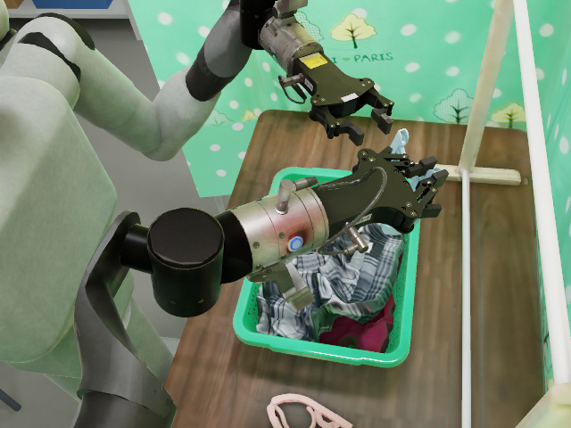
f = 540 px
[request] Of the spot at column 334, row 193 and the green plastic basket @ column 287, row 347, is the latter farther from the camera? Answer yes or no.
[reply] Yes.
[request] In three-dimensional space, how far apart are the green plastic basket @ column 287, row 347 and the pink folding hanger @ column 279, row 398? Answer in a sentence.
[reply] The distance from the green plastic basket @ column 287, row 347 to the pink folding hanger @ column 279, row 398 is 11.1 centimeters.
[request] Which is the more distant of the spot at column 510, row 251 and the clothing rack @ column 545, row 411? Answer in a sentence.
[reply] From the camera's viewpoint, the farther of the spot at column 510, row 251 and the clothing rack @ column 545, row 411 is the spot at column 510, row 251.
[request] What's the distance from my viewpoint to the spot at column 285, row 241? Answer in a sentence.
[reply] The depth of the spot at column 285, row 241 is 43.7 centimeters.
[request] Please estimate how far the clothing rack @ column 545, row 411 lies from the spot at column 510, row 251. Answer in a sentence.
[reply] Between the clothing rack @ column 545, row 411 and the spot at column 510, row 251, the distance is 62.7 centimeters.
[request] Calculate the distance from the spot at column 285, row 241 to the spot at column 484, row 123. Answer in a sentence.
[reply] In the real scene, the spot at column 285, row 241 and the spot at column 484, row 123 are separated by 66.1 centimeters, point to point.
